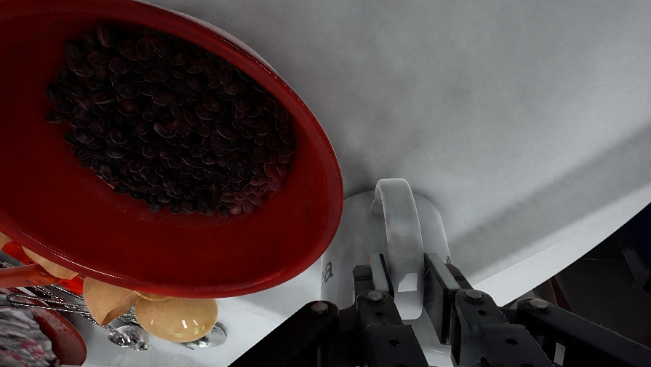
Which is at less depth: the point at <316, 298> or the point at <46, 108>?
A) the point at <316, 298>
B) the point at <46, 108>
B)
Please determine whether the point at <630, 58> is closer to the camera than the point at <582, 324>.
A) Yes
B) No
B)
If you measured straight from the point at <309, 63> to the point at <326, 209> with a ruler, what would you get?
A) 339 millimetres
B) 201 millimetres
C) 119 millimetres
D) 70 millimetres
D)
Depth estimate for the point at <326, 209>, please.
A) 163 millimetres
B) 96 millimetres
A)
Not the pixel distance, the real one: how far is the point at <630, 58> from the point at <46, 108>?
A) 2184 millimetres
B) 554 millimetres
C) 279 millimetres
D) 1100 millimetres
C)
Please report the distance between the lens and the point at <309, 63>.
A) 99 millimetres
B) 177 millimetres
B)
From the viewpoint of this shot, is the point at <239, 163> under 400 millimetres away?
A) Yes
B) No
A)
